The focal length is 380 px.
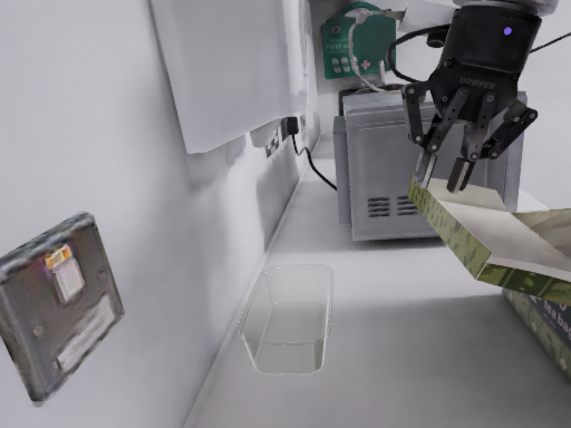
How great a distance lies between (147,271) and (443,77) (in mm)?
331

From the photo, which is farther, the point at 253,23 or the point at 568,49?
the point at 568,49

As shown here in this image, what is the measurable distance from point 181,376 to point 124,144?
9.20 inches

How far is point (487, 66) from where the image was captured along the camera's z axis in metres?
0.340

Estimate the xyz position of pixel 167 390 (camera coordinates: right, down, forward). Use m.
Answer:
(-0.110, 0.166, 0.355)

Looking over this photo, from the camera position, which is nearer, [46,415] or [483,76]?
[46,415]

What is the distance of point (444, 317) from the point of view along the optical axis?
501 mm

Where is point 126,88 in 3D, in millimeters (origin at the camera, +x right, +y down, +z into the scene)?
(-133, -105, 317)

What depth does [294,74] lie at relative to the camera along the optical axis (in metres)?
0.411

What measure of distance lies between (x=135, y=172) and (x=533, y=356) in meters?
0.457

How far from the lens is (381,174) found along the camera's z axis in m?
0.658

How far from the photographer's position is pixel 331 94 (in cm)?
206.7

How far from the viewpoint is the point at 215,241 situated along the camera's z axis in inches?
19.44

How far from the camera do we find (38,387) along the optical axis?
0.208 metres

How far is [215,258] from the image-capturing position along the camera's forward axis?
1.610ft

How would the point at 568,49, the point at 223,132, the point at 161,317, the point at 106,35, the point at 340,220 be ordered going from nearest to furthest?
the point at 106,35
the point at 161,317
the point at 223,132
the point at 340,220
the point at 568,49

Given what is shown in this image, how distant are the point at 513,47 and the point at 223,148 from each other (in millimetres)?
361
